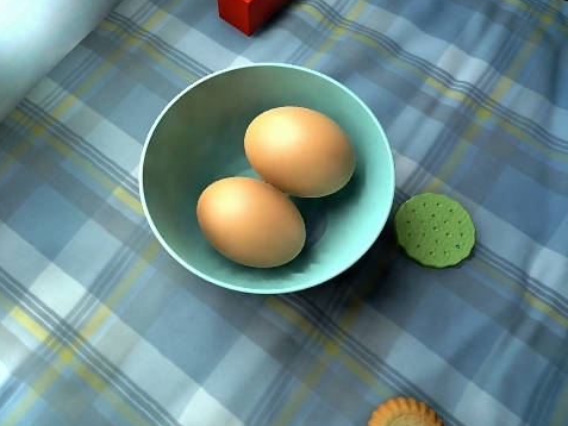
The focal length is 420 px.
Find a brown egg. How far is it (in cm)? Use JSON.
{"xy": [288, 143], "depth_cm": 20.0}
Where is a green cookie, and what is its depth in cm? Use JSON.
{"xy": [425, 225], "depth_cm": 23.9}
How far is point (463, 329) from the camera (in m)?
0.22
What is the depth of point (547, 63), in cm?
27.7
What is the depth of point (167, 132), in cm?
21.4
